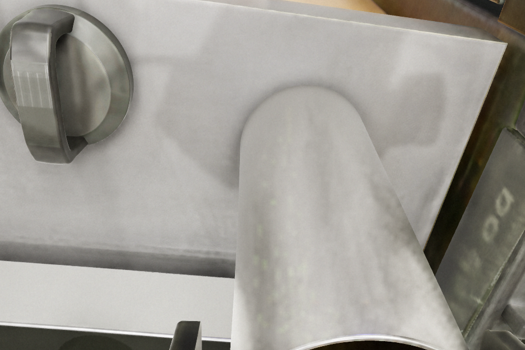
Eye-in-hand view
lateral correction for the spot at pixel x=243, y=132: left
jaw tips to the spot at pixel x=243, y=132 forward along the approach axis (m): 0.149
